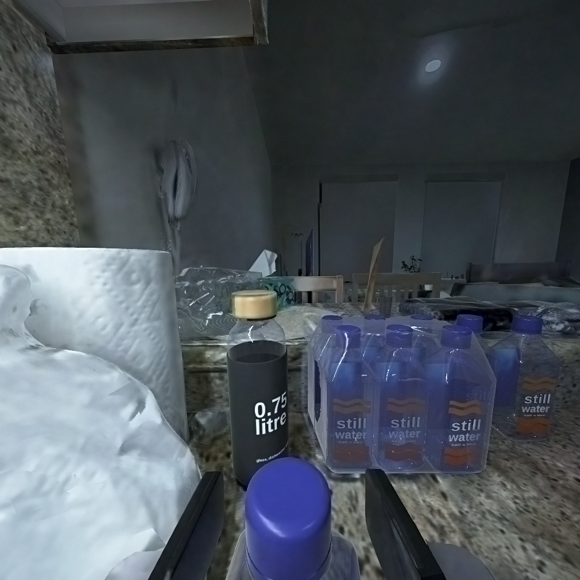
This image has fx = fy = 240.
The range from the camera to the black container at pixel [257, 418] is 25.4 cm.
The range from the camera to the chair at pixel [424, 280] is 117.8 cm.
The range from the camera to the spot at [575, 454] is 30.5 cm.
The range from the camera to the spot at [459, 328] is 28.2 cm.
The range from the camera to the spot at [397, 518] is 6.6 cm.
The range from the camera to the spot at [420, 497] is 25.0 cm.
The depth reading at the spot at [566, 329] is 43.6 cm.
